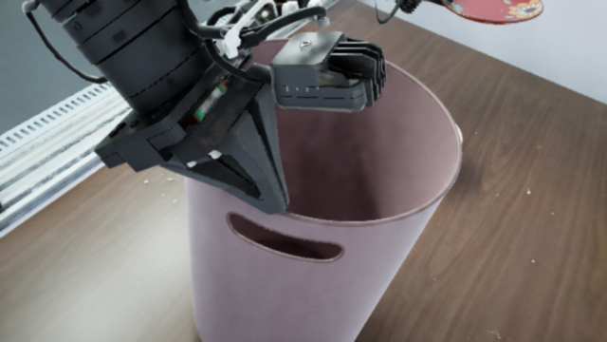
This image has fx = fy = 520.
**Question:** I wonder if point <13, 337> is further away from the camera than point <150, 77>.
**Answer:** Yes.

**Question:** I wonder if point <139, 134> is further away from the camera than point <456, 52>.
**Answer:** No.

**Question:** I wonder if point <390, 5> is further away from the camera than point <160, 232>.
**Answer:** Yes.

**Question:** How far is point <139, 134> to point <150, 77>, in centimeters? Just the number.
**Answer:** 3.0

**Question:** Estimate how far point <456, 52> lies from point <160, 232> in the physical scene. Answer in centimeters. Just the number.
**Answer:** 73.5

